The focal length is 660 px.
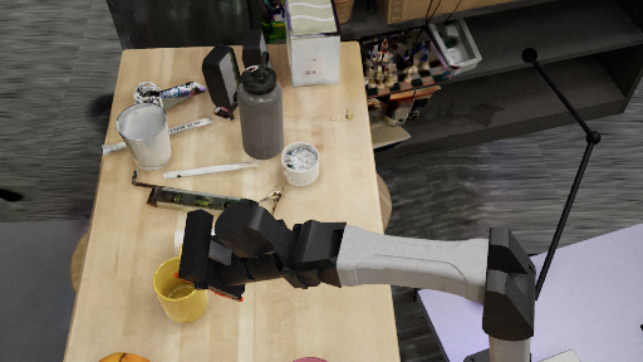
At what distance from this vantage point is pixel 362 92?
156.5 cm

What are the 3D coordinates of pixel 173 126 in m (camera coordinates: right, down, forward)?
(-0.337, -0.125, 1.502)

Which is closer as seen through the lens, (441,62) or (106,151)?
(106,151)

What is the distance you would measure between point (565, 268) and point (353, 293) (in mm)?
542

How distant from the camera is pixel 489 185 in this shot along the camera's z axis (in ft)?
8.58

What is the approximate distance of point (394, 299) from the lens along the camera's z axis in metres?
2.31

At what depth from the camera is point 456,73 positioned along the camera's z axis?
8.017 feet

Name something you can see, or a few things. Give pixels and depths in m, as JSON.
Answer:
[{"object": "wrapped straw", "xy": [210, 121], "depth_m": 1.500}, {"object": "white stick", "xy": [197, 171], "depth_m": 1.410}, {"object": "white container", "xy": [302, 171], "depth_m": 1.351}, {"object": "white box", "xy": [319, 54], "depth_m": 1.501}, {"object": "whitish grey cup", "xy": [137, 132], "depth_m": 1.428}, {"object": "grey water bottle", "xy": [258, 117], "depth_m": 1.329}]

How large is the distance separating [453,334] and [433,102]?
153.3 cm

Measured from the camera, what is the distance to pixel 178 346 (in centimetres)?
118.5

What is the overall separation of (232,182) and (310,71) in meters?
0.34

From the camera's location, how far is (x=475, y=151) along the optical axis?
2.72 m

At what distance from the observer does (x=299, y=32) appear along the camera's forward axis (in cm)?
145.9

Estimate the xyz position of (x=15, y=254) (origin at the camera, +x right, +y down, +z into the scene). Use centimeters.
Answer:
(-113.7, 27.3, 244.9)

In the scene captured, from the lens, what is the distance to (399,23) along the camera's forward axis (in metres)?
2.11

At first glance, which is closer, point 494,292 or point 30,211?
point 494,292

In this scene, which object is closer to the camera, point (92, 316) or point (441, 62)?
point (92, 316)

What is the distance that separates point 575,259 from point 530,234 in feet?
3.27
